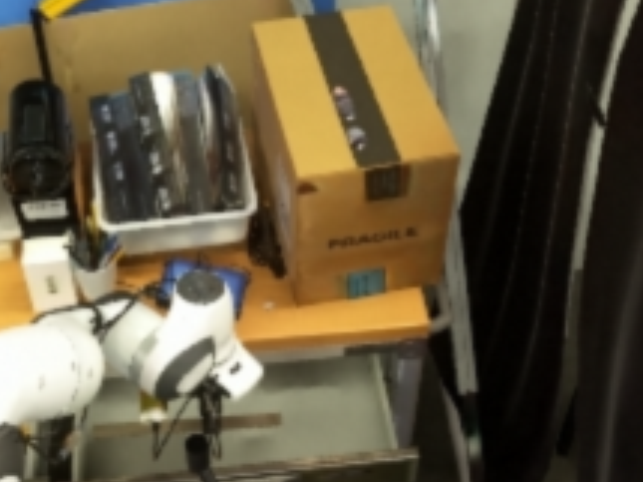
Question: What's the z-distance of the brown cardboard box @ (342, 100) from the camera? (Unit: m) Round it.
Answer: 1.7

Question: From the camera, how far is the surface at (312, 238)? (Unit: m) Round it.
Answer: 1.7

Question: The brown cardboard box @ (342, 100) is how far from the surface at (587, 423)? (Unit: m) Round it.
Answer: 0.7

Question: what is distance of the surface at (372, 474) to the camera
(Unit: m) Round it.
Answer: 1.7

